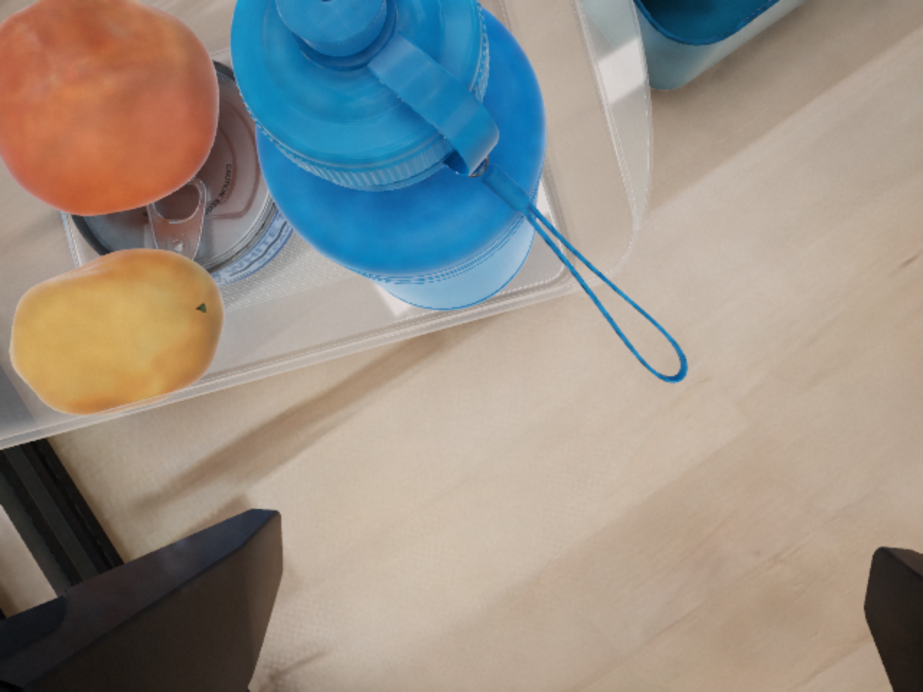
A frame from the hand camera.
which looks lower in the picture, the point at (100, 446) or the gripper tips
the gripper tips
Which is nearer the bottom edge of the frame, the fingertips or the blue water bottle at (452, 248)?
the fingertips
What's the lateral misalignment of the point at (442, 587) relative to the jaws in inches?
left by 1.4 in
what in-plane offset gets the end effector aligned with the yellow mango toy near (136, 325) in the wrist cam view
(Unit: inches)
left by 5.0 in and up by 0.1 in
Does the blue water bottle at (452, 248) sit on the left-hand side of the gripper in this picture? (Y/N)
Y
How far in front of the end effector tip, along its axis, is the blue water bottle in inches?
about 3.4 in
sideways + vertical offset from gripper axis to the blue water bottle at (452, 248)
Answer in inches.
left by 0.9 in and up by 1.3 in
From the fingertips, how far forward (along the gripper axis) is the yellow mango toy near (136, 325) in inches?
about 5.3 in
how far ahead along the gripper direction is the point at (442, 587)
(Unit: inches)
about 7.2 in
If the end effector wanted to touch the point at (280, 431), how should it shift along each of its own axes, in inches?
left by 4.2 in, down by 2.3 in and forward by 7.9 in
